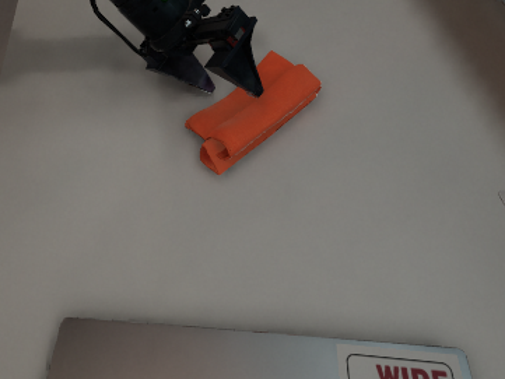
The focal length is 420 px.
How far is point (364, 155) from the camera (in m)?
0.457
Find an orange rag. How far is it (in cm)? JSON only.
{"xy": [281, 102], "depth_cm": 46.4}
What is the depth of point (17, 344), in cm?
37.0
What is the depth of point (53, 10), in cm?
65.0
